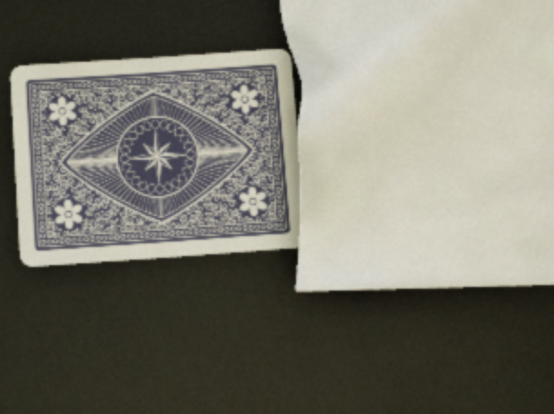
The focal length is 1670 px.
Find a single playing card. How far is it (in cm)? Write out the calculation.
Location: (128, 182)
Edges: (150, 58), (163, 257)
Size in pixels = √((163 - 150)² + (257 - 58)²) = 199 px
Actual size ≈ 6.3 cm
Depth = focal length × actual size / size in pixels = 1670 × 6.3 / 199 = 52.9 cm
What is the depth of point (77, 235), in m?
0.51
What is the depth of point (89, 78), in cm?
52.3
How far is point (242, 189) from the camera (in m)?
0.52
